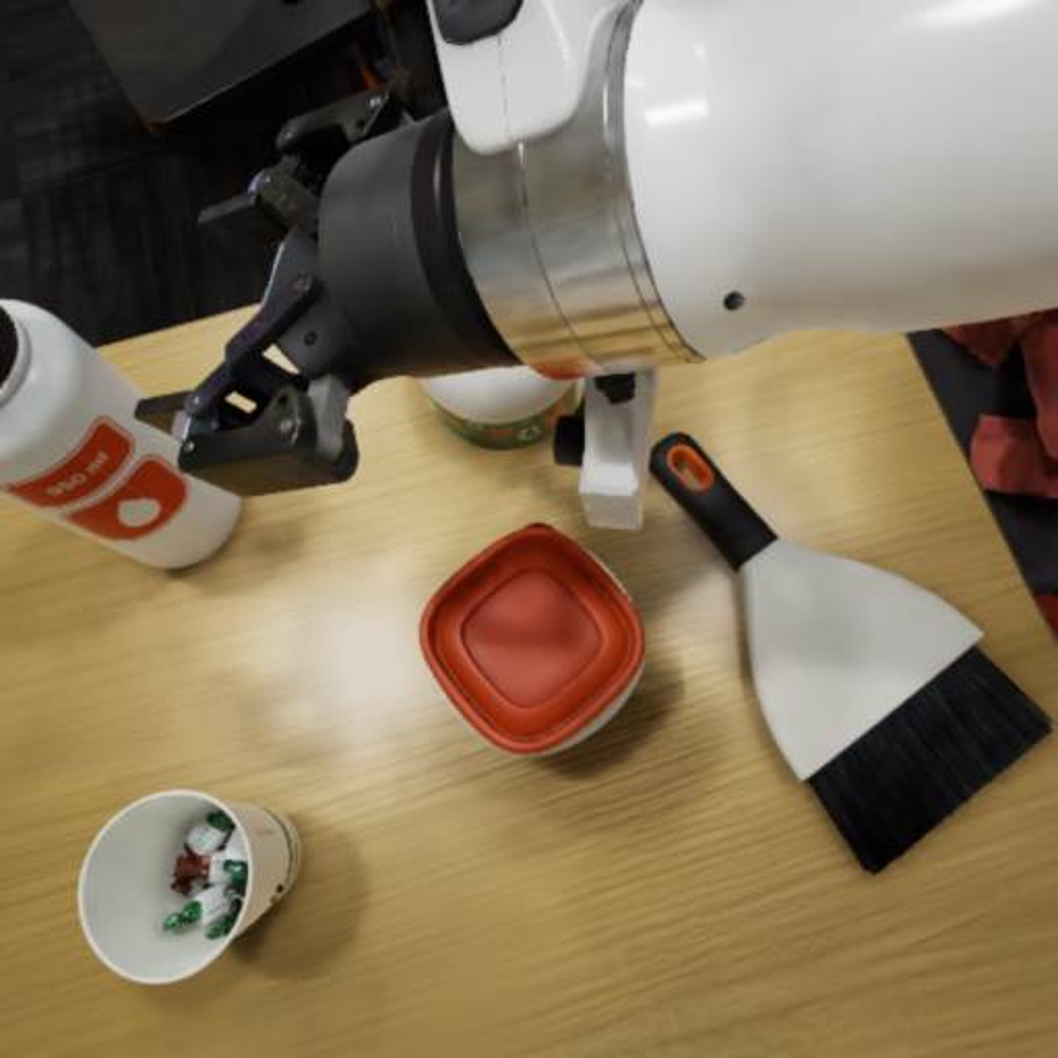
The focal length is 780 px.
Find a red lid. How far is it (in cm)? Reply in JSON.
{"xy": [527, 693], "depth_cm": 43.0}
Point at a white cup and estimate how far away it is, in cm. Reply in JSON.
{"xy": [120, 891], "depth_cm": 41.2}
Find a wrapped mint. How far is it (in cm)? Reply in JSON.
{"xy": [199, 839], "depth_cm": 45.2}
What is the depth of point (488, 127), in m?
0.178
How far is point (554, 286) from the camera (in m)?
0.186
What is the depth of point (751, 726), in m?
0.492
